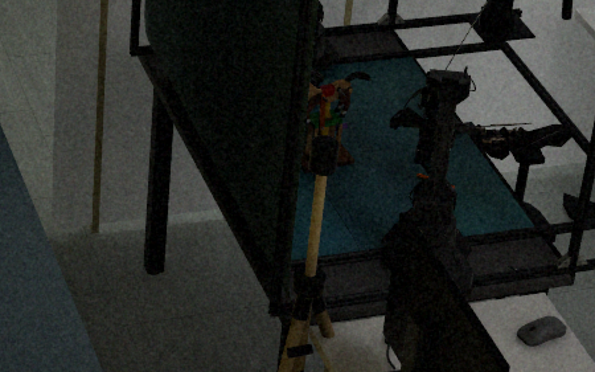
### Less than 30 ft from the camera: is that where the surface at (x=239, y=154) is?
Yes.

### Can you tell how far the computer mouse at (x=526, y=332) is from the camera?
About 15.4 ft.

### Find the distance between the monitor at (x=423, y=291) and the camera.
Maybe 14.2 ft.

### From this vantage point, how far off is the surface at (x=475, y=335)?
Roughly 13.4 ft.

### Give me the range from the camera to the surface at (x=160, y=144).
Roughly 18.8 ft.

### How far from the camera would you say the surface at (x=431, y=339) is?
The surface at (x=431, y=339) sits about 14.2 ft away.

